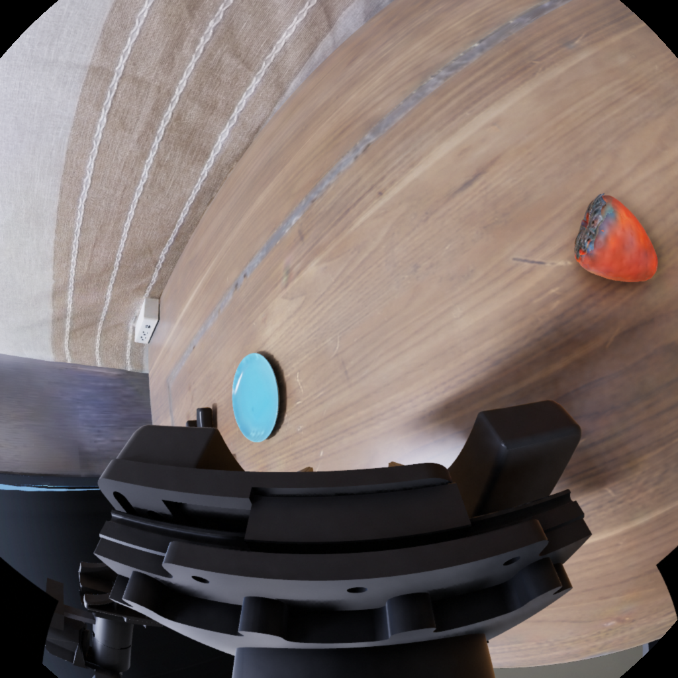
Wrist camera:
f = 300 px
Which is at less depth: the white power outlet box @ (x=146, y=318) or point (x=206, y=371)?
point (x=206, y=371)
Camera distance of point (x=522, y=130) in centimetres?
15.2 centimetres
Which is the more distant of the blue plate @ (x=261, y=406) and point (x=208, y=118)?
point (x=208, y=118)
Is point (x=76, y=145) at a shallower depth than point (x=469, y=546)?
no
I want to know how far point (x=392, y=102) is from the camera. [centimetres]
23.6 centimetres
